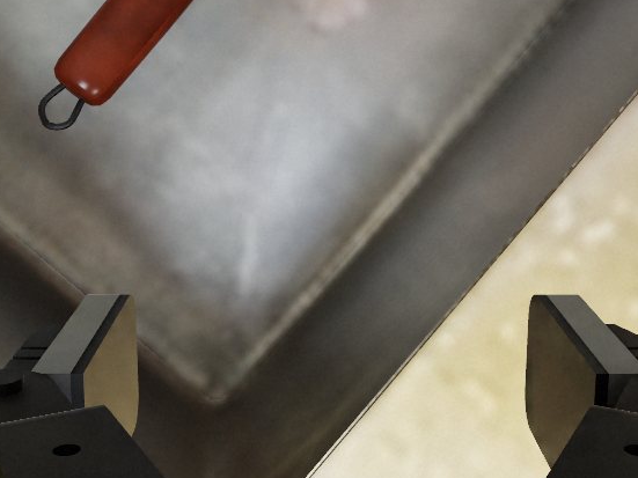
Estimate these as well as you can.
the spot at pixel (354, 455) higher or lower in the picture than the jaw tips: lower
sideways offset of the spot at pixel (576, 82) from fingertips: right 11cm
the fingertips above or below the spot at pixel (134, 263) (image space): below
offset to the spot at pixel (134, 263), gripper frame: left 10cm, down 9cm and forward 39cm
